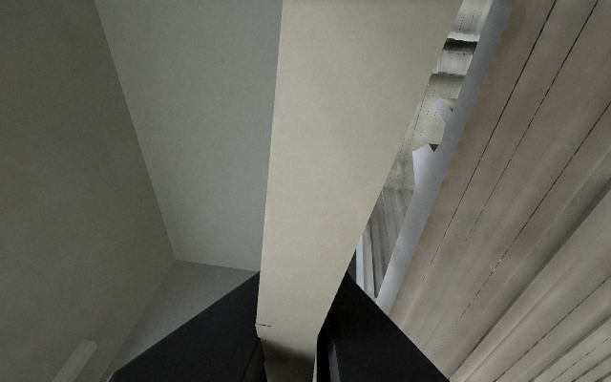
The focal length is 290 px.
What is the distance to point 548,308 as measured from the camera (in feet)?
0.540

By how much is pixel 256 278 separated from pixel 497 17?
110mm

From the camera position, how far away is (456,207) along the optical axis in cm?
13.1

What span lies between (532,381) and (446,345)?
75mm

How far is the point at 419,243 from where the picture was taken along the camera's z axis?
146 millimetres

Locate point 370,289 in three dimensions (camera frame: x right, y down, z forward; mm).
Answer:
(66, 99, 294)

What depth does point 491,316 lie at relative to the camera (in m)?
0.177

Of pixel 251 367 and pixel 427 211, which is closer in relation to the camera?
pixel 251 367

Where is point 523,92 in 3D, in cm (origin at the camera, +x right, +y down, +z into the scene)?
(7.4, -3.4, 9.9)

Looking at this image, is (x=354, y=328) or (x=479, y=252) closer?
(x=354, y=328)

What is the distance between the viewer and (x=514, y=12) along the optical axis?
0.286 feet

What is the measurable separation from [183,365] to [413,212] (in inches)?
5.46

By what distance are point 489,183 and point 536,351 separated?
14.6 cm

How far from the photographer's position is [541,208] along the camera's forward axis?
12.6 cm

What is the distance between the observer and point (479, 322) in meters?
0.182

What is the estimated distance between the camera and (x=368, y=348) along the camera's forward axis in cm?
5.1

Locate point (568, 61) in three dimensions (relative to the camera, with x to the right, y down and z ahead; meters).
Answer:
(0.083, -0.041, 0.092)

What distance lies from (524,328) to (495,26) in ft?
0.574

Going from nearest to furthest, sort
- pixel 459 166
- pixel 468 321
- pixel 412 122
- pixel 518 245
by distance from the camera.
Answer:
1. pixel 459 166
2. pixel 518 245
3. pixel 468 321
4. pixel 412 122

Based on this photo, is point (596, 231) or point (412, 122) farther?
point (412, 122)

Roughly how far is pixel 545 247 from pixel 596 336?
3.35 inches

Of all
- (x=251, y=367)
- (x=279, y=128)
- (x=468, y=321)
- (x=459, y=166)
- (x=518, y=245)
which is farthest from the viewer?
(x=468, y=321)

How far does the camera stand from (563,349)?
0.186 m
